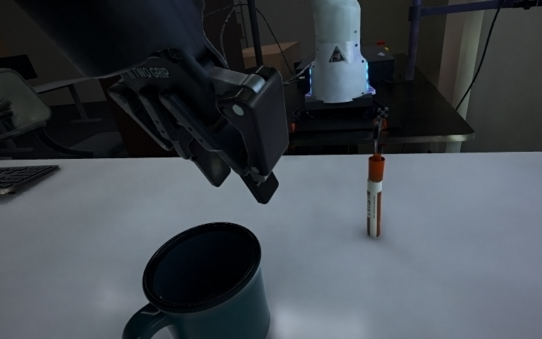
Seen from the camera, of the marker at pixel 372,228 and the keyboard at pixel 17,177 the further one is the keyboard.
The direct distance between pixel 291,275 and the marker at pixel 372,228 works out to 12.4 centimeters.
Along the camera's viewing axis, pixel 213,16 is 179.6 centimeters out.
